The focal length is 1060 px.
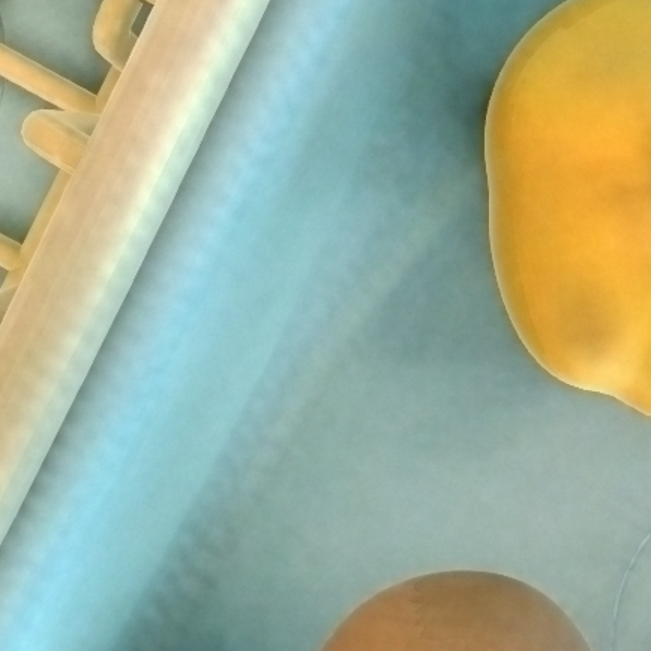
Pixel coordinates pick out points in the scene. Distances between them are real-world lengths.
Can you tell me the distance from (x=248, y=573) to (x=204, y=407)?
43mm

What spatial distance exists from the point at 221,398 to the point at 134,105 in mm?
55

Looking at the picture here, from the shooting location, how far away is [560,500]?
165mm

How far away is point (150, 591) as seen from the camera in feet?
0.557

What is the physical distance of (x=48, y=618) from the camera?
12.9 cm

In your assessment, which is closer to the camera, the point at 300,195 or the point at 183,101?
the point at 183,101

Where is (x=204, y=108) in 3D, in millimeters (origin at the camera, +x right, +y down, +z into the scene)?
(-12, -21, 104)

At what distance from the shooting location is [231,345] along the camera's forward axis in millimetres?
138

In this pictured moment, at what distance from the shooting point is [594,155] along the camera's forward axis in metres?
0.105

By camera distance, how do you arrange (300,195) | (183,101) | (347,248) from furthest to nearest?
1. (347,248)
2. (300,195)
3. (183,101)

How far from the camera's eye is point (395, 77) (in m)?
0.140

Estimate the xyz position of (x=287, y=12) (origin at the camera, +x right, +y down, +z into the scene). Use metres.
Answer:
(-0.004, -0.031, 0.107)

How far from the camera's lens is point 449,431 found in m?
0.166

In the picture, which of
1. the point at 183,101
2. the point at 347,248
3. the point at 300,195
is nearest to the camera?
the point at 183,101

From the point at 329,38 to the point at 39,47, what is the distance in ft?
0.225

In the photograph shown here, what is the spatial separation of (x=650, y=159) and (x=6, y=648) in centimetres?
8.9

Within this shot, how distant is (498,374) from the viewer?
0.164 m

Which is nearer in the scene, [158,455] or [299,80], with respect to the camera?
[299,80]

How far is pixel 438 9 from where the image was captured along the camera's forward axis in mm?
141

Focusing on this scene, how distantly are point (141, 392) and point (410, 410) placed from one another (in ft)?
0.195

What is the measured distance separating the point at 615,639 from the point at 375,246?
75 mm

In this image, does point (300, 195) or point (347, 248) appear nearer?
point (300, 195)

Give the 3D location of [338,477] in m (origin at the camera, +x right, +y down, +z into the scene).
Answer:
(0.002, 0.024, 0.169)
